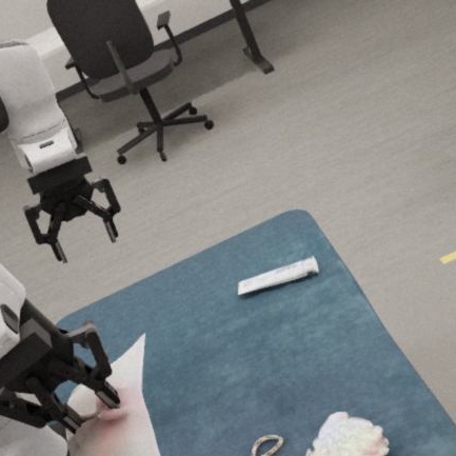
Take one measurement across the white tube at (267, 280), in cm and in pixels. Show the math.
True size ≈ 15.5 cm
Edge pixels: (238, 290), (304, 268)
Apparent size = √((304 − 238)² + (290 − 268)²) = 70 px
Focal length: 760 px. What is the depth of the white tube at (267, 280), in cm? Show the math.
Distance = focal length × true size ÷ apparent size = 760 × 15.5 ÷ 70 = 168.3 cm
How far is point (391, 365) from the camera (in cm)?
129.8
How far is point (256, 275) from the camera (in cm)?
169.4
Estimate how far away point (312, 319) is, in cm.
148.7
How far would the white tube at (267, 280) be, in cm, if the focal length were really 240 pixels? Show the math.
Distance = focal length × true size ÷ apparent size = 240 × 15.5 ÷ 70 = 53.1 cm
